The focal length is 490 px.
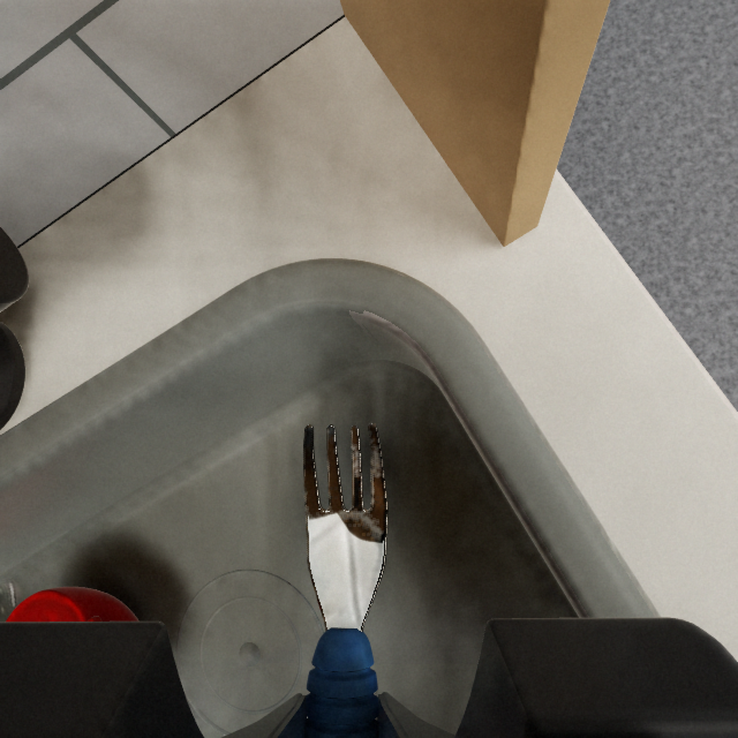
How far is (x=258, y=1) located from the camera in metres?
0.114

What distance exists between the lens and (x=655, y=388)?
0.103 metres

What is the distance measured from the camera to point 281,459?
184 mm

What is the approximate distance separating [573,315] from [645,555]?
51mm

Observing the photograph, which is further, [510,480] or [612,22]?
[612,22]

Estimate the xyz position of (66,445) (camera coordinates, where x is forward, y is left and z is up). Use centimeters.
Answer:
(12.6, 7.7, -2.0)

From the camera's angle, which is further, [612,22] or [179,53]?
[612,22]

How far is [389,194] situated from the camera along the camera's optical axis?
12.0 centimetres

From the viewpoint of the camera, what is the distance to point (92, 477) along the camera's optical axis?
6.07 inches

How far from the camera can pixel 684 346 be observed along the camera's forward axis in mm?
103

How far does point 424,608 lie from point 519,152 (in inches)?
5.78

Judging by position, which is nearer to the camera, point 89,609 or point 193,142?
point 193,142

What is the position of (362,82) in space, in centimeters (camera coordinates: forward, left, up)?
(12.5, 0.2, 7.3)

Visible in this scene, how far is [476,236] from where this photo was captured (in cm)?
11.4

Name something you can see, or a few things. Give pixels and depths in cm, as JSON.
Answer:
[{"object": "blue handled utensil", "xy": [349, 686], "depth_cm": 12.8}]

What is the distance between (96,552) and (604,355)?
196mm

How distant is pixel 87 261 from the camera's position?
13.6cm

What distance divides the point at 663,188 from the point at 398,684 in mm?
784
